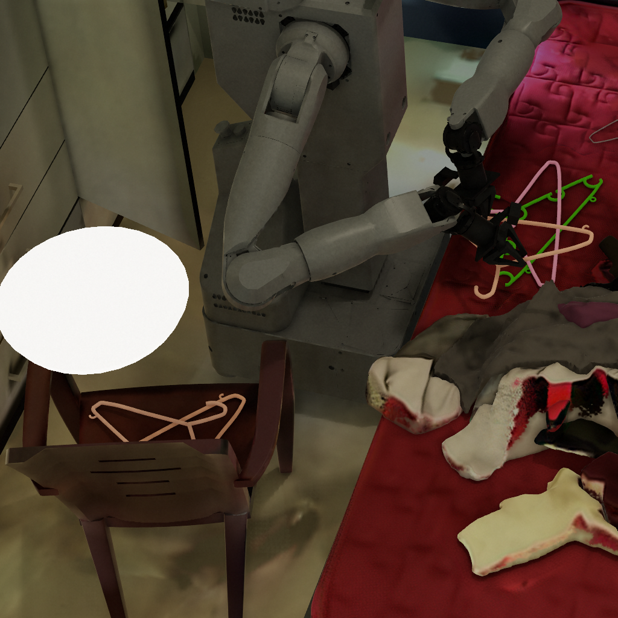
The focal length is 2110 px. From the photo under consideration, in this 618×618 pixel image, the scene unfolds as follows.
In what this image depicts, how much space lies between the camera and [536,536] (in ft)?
14.005

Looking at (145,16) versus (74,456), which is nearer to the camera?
(74,456)

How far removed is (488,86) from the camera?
4557 mm

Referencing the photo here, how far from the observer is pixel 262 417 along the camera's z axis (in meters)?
4.384

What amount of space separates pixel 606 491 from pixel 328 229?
77.8 cm

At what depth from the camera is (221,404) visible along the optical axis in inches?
185.55

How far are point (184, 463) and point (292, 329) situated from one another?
0.875m

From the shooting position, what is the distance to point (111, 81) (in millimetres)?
4909

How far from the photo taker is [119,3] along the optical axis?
4.682m

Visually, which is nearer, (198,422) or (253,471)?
(253,471)

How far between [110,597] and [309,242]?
3.118 ft

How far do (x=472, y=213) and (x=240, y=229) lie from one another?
489mm

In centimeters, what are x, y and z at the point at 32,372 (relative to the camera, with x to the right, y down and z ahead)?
(-59.0, 13.6, 450.1)

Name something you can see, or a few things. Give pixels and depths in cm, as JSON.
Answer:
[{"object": "pink plastic hanger", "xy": [536, 175], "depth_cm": 496.5}, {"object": "wardrobe door", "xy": [114, 65], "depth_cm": 485.6}, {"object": "cream garment", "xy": [575, 518], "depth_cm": 427.8}, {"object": "grey garment", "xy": [535, 327], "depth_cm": 452.2}, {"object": "peach hanger", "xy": [552, 226], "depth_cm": 450.2}]

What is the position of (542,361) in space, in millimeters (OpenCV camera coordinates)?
(490, 109, 4431)

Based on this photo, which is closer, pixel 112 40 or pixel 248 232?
pixel 248 232

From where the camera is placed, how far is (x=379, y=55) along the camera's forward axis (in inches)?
176.07

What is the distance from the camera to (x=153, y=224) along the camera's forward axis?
522.7 centimetres
